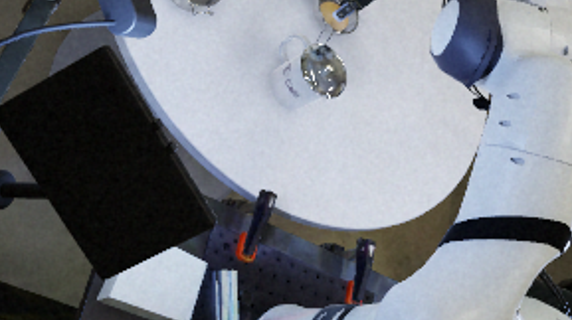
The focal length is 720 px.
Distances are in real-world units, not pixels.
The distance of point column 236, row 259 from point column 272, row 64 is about 1.2 feet.
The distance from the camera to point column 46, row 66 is 5.9 feet.
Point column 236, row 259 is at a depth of 3.4 feet.
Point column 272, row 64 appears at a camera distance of 4.1 feet.
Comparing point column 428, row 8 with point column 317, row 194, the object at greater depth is point column 428, row 8.
